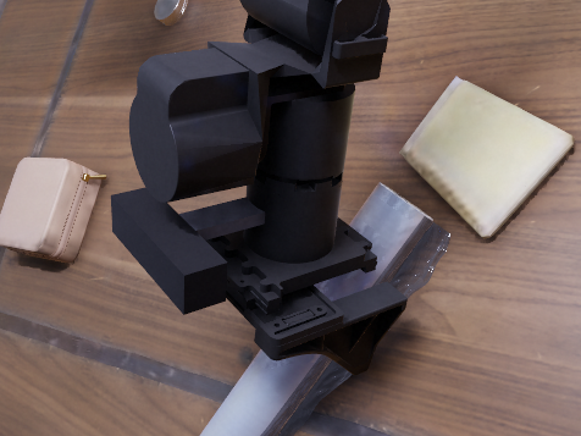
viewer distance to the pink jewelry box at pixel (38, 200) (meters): 0.783
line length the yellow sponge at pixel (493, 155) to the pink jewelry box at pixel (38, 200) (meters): 0.482
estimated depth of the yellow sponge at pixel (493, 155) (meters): 0.507
